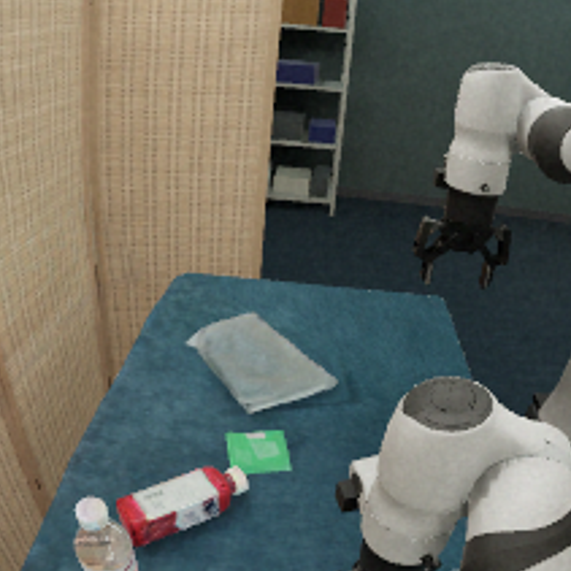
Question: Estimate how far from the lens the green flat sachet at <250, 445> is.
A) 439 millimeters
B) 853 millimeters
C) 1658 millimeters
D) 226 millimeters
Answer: B

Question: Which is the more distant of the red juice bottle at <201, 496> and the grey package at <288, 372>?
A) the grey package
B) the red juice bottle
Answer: A

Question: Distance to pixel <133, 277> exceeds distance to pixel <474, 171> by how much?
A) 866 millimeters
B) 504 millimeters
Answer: A

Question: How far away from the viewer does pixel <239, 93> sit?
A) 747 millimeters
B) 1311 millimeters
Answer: B

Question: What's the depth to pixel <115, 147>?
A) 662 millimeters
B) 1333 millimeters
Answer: B

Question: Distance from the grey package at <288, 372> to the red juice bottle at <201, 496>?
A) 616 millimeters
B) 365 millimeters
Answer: B

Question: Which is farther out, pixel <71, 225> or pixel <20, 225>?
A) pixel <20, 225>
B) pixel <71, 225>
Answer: B

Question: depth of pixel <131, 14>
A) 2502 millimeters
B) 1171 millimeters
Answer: B

